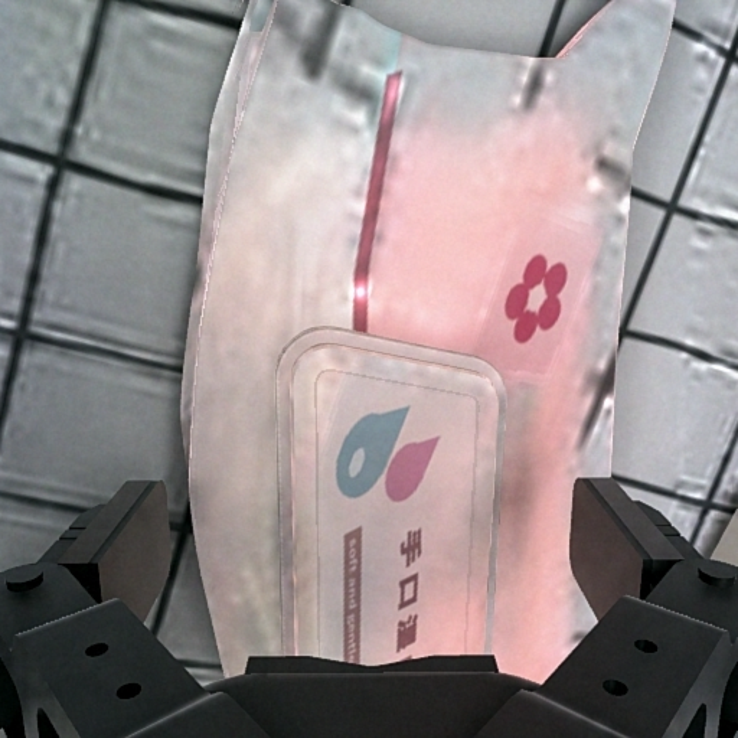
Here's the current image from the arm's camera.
estimated 3D distance, point (29,48) to point (307,633): 14.0 centimetres.
depth to point (506,412): 16.3 centimetres.
farther-by point (526,624) vs point (29,48): 3.2 centimetres.
measured distance point (675,90) to point (526,624): 14.0 centimetres.
